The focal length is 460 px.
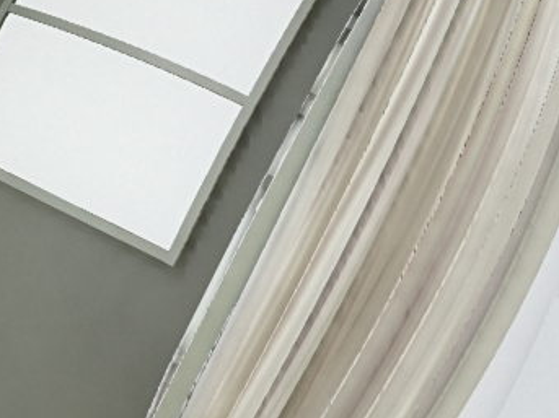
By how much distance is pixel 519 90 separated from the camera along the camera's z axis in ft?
1.162

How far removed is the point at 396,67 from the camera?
0.340 m

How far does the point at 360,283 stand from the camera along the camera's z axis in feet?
1.112

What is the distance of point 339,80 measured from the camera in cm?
34.0

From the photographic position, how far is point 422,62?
1.103 feet

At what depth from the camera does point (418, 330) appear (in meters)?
0.341

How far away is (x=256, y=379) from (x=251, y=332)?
0.036 meters

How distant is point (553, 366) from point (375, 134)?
20.0 centimetres

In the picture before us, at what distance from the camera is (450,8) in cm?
33.8

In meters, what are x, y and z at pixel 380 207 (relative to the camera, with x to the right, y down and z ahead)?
(0.074, -0.002, 0.336)

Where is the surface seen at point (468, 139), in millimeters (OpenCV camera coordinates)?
(147, -59, 345)

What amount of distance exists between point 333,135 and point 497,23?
0.601 ft

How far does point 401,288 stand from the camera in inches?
13.36

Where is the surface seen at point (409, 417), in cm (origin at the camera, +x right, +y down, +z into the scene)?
(10.9, 16.5, 33.9)

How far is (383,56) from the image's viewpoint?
33.7cm

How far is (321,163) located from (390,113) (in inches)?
2.52
